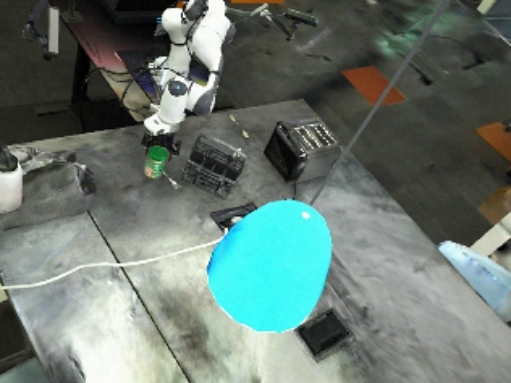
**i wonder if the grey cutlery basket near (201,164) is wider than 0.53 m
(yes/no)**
No

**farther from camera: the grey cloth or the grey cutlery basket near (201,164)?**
The grey cutlery basket

